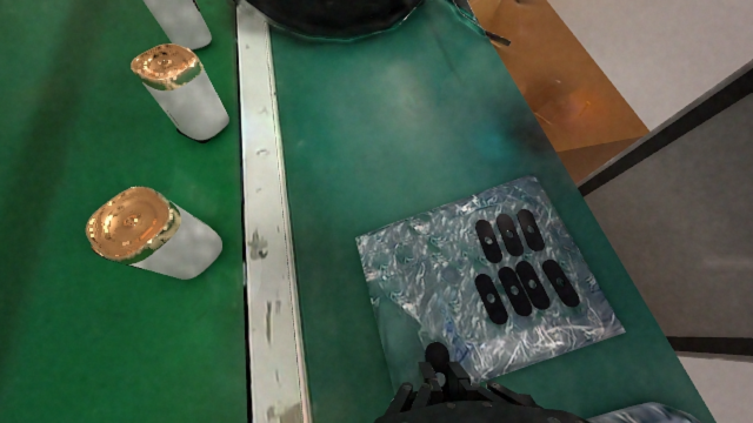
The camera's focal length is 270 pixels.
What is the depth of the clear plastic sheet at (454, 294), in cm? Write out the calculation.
Real size ≈ 19.7 cm
Edge pixels: (376, 322), (580, 252)
Size in pixels = √((580 - 376)² + (322 - 252)²) = 216 px
Distance = focal length × real size / size in pixels = 270 × 19.7 / 216 = 24.6 cm
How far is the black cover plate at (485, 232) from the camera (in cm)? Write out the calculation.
Real size ≈ 4.2 cm
Edge pixels: (480, 219), (496, 263)
Size in pixels = √((496 - 480)² + (263 - 219)²) = 47 px
Distance = focal length × real size / size in pixels = 270 × 4.2 / 47 = 24.1 cm
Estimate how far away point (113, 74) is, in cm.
33.9
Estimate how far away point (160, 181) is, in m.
0.280
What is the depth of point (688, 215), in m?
0.262
